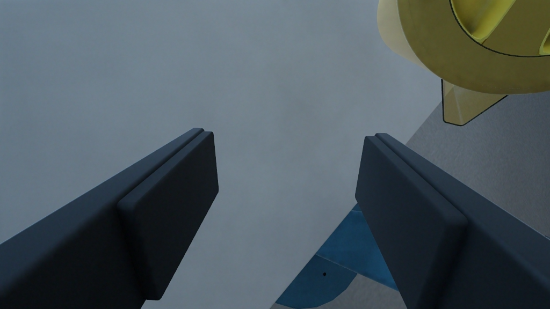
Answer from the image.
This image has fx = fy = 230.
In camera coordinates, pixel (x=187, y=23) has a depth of 351 millimeters.
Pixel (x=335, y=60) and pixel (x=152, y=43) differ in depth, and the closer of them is pixel (x=152, y=43).
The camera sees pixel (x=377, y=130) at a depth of 458 millimeters.
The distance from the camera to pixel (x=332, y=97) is 430 millimeters.
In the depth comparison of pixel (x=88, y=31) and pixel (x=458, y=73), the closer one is pixel (x=458, y=73).
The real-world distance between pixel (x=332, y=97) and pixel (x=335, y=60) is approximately 79 millimeters.
